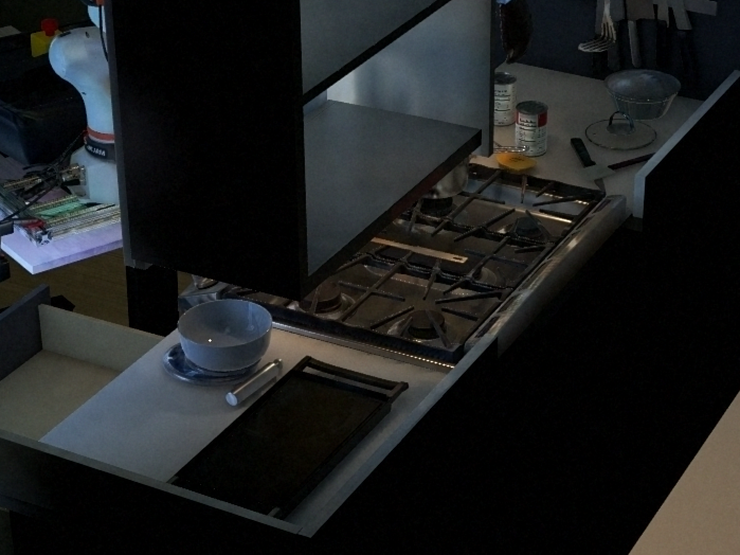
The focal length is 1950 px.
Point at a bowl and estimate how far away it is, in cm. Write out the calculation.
Location: (228, 329)
Edges: (179, 335), (270, 335)
Span in the image = 270 - 179 = 91 px
Physical span ≈ 16.9 cm
Distance from the camera = focal length × physical span / span in the image = 1950 × 16.9 / 91 = 362.1 cm
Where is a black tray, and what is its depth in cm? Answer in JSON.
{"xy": [281, 454], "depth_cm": 342.8}
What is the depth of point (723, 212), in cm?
491.0
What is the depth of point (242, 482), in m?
3.35
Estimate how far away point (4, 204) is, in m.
4.23
